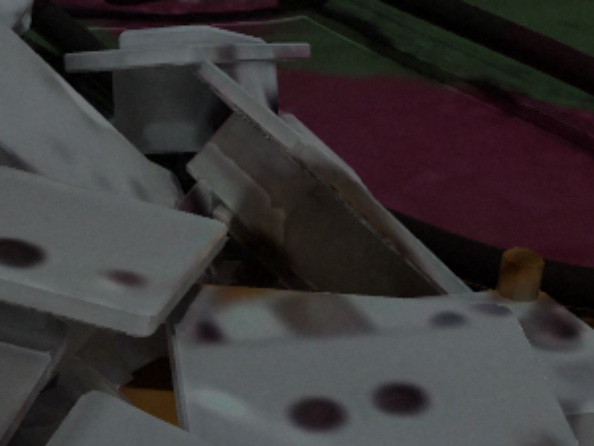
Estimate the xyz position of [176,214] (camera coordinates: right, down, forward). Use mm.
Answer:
(-15, -1, 224)

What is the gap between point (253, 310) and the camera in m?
0.215

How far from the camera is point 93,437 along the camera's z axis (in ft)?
0.553

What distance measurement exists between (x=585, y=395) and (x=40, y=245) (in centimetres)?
7.4

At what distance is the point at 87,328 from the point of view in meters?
0.213

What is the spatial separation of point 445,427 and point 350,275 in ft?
0.207

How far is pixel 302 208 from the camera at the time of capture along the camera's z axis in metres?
0.250

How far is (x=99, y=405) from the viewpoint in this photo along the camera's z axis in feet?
0.564

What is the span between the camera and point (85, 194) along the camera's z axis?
0.732 ft

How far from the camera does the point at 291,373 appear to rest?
0.203 metres

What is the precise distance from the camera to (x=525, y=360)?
214 mm

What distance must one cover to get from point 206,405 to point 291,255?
61mm

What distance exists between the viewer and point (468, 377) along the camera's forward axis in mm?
208

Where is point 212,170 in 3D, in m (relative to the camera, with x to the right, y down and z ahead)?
(-0.013, -0.008, 0.267)

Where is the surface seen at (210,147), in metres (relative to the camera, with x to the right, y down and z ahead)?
(-0.013, -0.012, 0.271)

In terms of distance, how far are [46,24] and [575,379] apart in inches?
6.32
